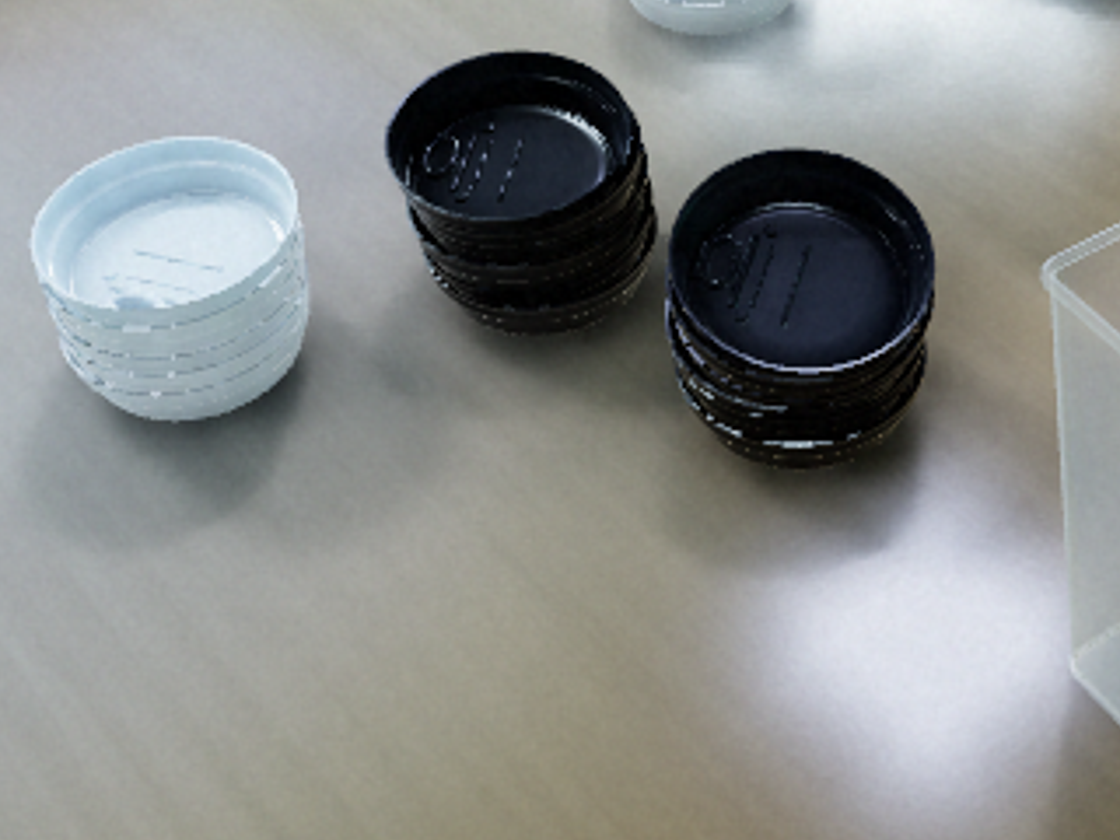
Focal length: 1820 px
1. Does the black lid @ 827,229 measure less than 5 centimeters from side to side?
Nope
